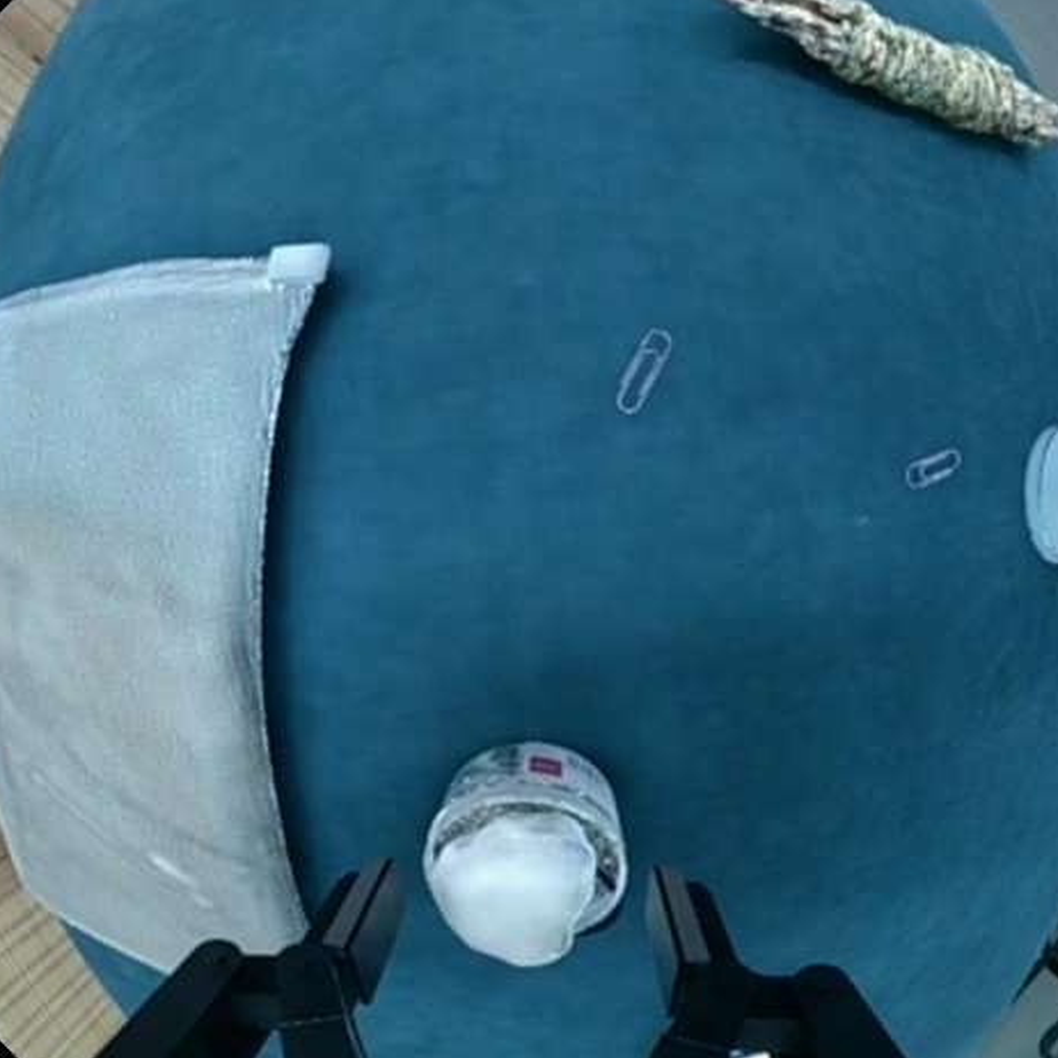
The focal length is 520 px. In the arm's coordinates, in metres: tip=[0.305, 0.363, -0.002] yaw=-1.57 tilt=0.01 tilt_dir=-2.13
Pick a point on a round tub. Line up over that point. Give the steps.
Round tub: pixel (507, 779)
Spot straight below the gripper: (526, 852)
Error right in the image ≈ -0.005 m
Error up in the image ≈ 0.025 m
Image right, in the arm's axes = (cos(yaw), sin(yaw)) = (cos(-1.57), sin(-1.57)) = (0.001, -1.000)
Image up, in the arm's axes = (-sin(yaw), cos(yaw)) = (1.000, 0.001)
Move = error right · image right + error up · image up = -0.005 · (0.001, -1.000) + 0.025 · (1.000, 0.001) = (0.025, 0.005) m
Target = tip + move = (0.305, 0.363) + (0.025, 0.005) = (0.330, 0.368) m
Distance to move = √(0.025² + 0.005²) = 0.025 m
Lined up to begin with (within 0.02 m)? 0.025 ≥ 0.02, so no
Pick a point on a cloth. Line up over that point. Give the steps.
Cloth: pixel (81, 685)
Spot straight below the gripper: (526, 852)
Error right in the image ≈ -0.155 m
Error up in the image ≈ 0.040 m
Image right, in the arm's axes = (cos(yaw), sin(yaw)) = (cos(-1.57), sin(-1.57)) = (0.001, -1.000)
Image up, in the arm's axes = (-sin(yaw), cos(yaw)) = (1.000, 0.001)
Move = error right · image right + error up · image up = -0.155 · (0.001, -1.000) + 0.040 · (1.000, 0.001) = (0.040, 0.155) m
Target = tip + move = (0.305, 0.363) + (0.040, 0.155) = (0.345, 0.518) m
Distance to move = √(0.040² + 0.155²) = 0.160 m
Lined up to begin with (within 0.02 m)? 0.160 ≥ 0.02, so no
